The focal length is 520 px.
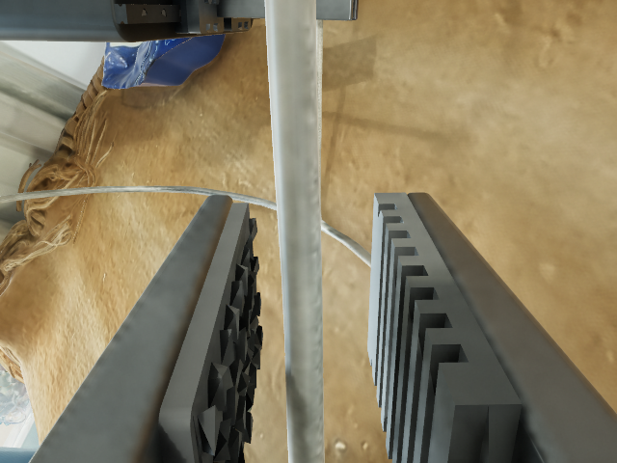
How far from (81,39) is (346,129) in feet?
0.472

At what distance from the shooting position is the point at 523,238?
208mm

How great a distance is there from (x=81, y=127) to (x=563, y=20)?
18.72 inches

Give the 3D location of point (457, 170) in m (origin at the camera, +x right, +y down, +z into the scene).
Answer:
(0.069, -0.028, 0.239)

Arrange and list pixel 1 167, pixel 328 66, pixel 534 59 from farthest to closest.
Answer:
pixel 1 167 → pixel 328 66 → pixel 534 59

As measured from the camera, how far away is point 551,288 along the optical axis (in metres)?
0.195

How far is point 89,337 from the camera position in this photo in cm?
44.0

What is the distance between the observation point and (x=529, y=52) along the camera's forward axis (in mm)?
230

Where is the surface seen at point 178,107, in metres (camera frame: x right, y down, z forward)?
(-0.112, -0.107, 0.447)

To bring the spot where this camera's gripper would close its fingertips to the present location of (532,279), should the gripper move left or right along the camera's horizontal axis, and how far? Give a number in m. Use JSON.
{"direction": "right", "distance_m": 0.086}

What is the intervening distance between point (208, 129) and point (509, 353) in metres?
0.388

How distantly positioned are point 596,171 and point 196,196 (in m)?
0.271

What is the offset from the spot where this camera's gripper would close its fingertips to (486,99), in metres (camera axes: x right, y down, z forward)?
(0.081, -0.067, 0.168)

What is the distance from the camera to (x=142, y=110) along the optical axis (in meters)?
0.499

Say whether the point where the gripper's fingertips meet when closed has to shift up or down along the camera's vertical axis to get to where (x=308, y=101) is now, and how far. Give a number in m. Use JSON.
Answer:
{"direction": "up", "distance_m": 0.017}

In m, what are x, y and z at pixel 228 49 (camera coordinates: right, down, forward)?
(-0.064, -0.146, 0.416)

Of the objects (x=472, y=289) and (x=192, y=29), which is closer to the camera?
(x=472, y=289)

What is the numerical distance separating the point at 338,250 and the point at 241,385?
0.222 m

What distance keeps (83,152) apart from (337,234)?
0.378 meters

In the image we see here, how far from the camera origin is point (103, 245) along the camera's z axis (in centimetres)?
47.1

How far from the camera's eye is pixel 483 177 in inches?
8.99

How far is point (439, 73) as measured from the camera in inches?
10.32

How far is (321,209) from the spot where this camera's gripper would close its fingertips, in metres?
0.222

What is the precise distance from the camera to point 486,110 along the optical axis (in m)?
0.237

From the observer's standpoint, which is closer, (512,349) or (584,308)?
(512,349)

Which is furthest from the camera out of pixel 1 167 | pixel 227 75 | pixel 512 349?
pixel 1 167

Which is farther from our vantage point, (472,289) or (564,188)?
(564,188)
